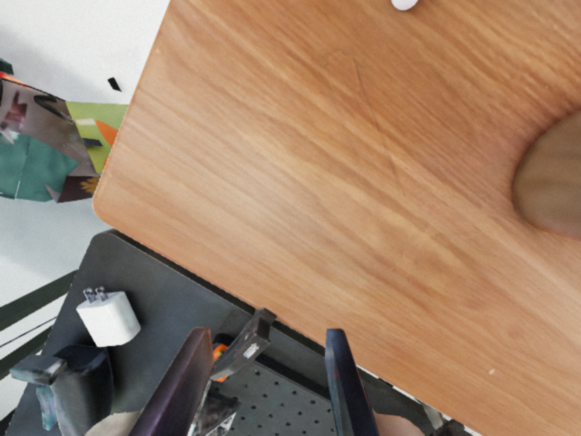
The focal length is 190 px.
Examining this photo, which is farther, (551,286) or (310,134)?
(551,286)

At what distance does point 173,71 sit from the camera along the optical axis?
13.2cm

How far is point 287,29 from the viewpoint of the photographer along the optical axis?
0.409ft

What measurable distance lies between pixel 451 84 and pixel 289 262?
0.571 feet

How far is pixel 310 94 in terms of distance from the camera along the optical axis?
134 mm

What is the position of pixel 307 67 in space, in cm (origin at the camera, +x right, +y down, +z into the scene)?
(1.1, -10.1, 13.0)

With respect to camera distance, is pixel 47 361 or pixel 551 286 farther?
pixel 47 361

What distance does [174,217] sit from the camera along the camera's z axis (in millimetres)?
161

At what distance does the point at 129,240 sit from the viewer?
0.19 m

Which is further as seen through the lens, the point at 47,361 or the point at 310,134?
the point at 47,361

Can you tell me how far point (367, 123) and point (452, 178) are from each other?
3.11 inches

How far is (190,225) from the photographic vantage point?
163mm

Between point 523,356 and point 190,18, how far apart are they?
405 millimetres

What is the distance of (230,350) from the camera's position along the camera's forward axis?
198mm

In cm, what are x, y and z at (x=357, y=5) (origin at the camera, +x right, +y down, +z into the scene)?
(4.1, -13.2, 12.1)

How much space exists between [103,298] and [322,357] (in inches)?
9.38

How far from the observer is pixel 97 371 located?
21.3cm

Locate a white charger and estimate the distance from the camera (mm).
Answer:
(105, 314), 185 mm
